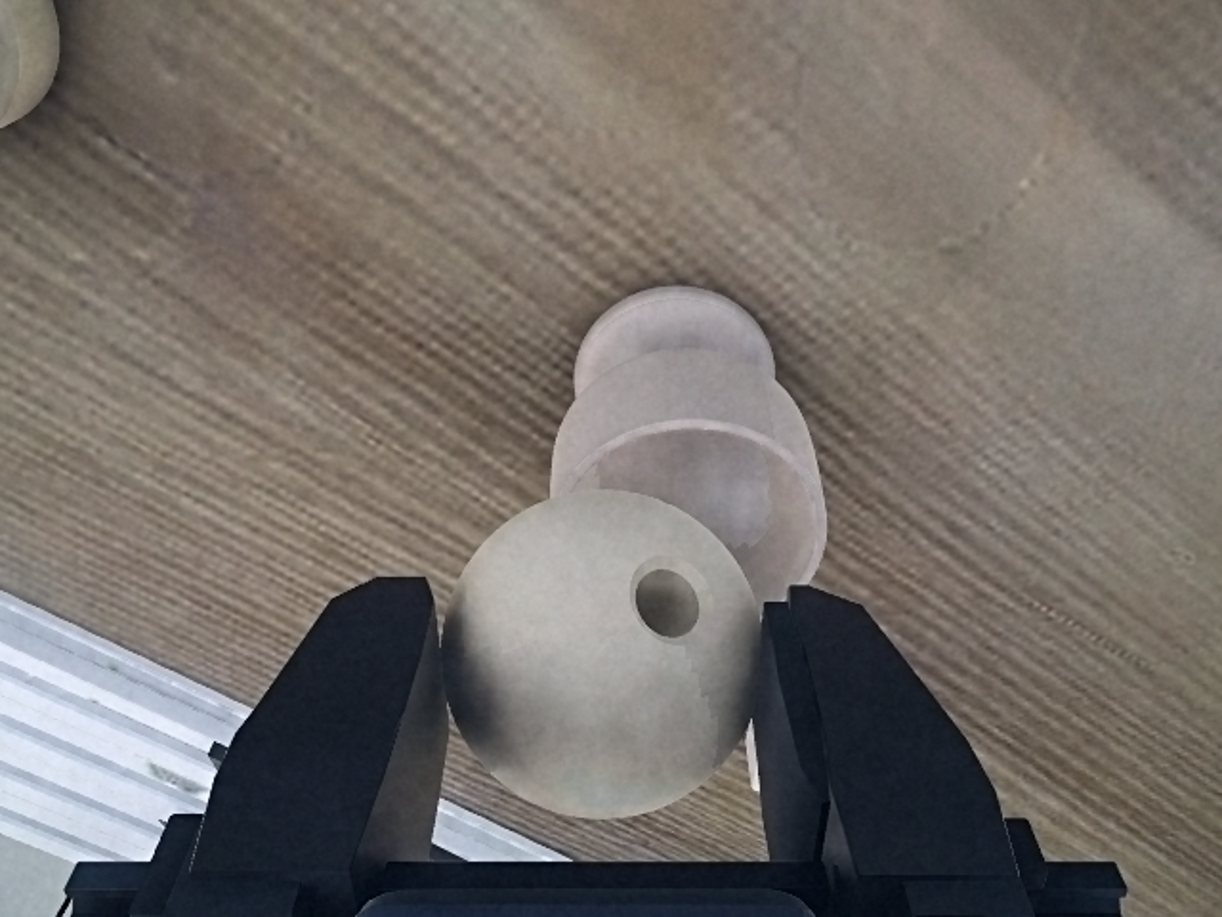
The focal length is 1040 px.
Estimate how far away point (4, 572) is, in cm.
25.4
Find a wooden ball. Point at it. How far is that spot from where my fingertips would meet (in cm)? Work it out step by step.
Where the fingertips would meet: at (601, 640), depth ~ 13.6 cm
Wooden ball: at (629, 633), depth ~ 11.8 cm
Ahead = object depth - fingertip depth = 11.8 - 13.6 = -1.8 cm
Right of the fingertips ~ 0.3 cm
Down from the fingertips ~ -0.4 cm
Total distance = sqrt(ahead**2 + right**2 + down**2) = sqrt((-1.8)**2 + 0.3**2 + (-0.4)**2) = 1.9 cm
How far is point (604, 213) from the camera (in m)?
0.205
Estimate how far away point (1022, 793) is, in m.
0.294
